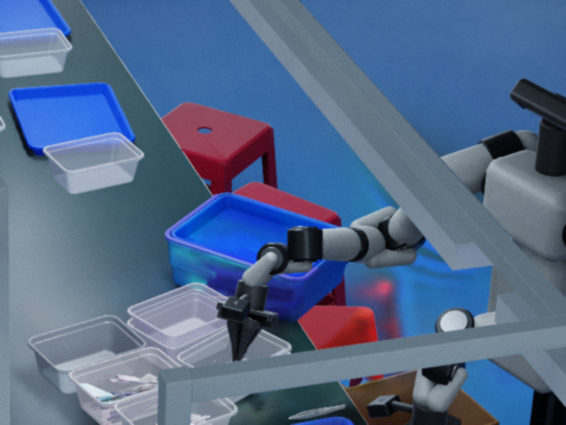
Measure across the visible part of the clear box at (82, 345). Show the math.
True size ≈ 18.7 cm
Edge pixels: (39, 373), (121, 321)
Size in the image = √((121 − 39)² + (373 − 321)²) = 97 px
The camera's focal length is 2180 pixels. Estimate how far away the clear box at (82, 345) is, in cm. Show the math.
Depth = focal length × true size ÷ size in the image = 2180 × 18.7 ÷ 97 = 420.3 cm
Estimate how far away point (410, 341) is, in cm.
246.6
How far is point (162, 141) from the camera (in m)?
4.914
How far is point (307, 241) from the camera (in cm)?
386.9
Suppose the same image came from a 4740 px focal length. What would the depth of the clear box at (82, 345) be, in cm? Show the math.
Depth = focal length × true size ÷ size in the image = 4740 × 18.7 ÷ 97 = 913.8 cm
